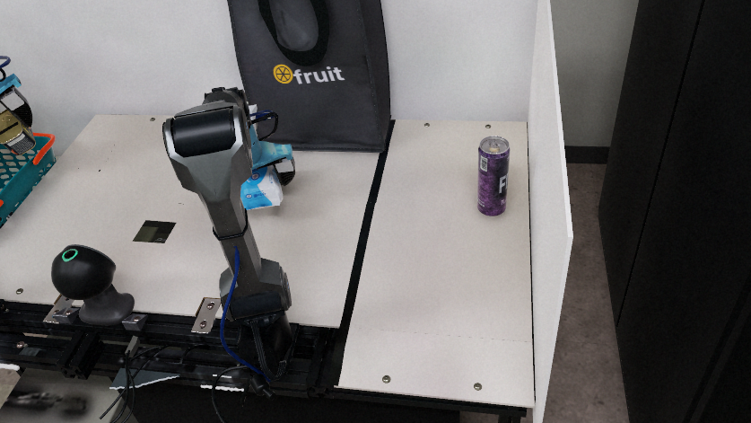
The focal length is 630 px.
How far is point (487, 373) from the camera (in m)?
0.97
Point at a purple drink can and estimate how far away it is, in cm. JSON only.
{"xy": [499, 156], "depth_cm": 112.2}
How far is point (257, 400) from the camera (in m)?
1.09
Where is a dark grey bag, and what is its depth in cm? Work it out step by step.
Position in the image: (312, 76)
Opposite edges: (236, 61), (387, 50)
Apparent size = sqrt((387 - 236)^2 + (61 - 50)^2) = 151 px
Real size: about 32.1 cm
Distance = focal length * real size / apparent size = 630 * 32.1 / 151 = 133.9 cm
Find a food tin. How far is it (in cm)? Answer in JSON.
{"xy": [21, 136], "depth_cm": 132.0}
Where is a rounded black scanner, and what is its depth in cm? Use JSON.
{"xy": [94, 269], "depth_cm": 102.6}
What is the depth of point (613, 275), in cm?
193.3
